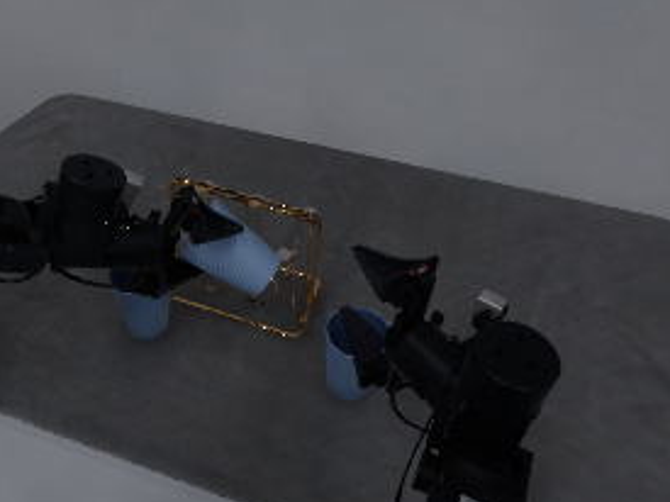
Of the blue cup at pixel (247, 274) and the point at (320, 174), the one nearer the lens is the blue cup at pixel (247, 274).
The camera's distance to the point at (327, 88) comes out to 1.154 m.
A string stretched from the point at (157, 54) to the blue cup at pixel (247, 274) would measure 0.759 m.
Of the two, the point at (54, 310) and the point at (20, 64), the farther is the point at (20, 64).
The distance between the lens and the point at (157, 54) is 1.182 m.
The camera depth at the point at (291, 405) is 0.745 m.
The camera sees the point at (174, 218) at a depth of 0.574 m.
